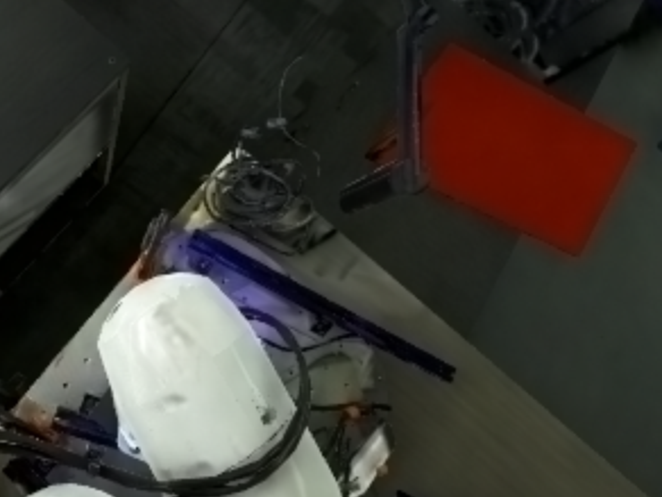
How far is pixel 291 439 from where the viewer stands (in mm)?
339

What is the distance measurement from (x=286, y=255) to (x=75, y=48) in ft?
1.418

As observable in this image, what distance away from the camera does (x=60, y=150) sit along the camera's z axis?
754mm

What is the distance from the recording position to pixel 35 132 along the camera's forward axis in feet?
2.150

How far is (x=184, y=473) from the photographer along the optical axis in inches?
13.22

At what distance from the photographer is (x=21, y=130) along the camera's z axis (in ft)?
2.125

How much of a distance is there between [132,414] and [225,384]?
0.215 feet

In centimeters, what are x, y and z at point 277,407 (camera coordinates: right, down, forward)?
(-4.2, 10.6, 36.4)

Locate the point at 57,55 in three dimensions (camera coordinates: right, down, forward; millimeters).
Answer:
(-393, -274, 680)

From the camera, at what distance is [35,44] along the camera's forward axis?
667 millimetres

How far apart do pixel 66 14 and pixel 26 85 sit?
0.124 metres

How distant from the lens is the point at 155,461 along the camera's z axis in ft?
1.137

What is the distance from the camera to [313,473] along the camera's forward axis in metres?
0.369

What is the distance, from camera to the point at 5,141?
0.637m

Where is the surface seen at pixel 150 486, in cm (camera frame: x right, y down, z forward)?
(-11.4, 14.4, 31.7)
